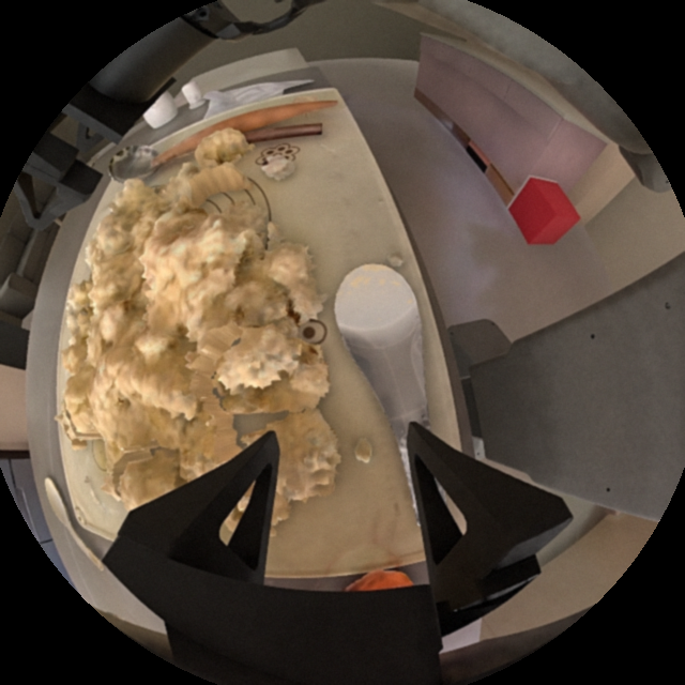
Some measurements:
Prompt: Does the wooden utensil @ 261,119 appear deeper in the image than the white tissue @ 242,93?
Response: no

Prompt: i need the depth for point 452,301
Tell me briefly.
Response: 120.4 cm from the camera.

Prompt: What's the z-distance of the steel ladle @ 140,162 from the camera? Answer in a sentence.
Response: It's 25.7 cm away.

Prompt: What's the distance from my viewpoint to point 472,211? Answer in a sentence.
Response: I'd estimate 134.8 cm.

Prompt: What depth does the camera see point 425,328 at? Tell me briefly.
Response: Around 19.5 cm.

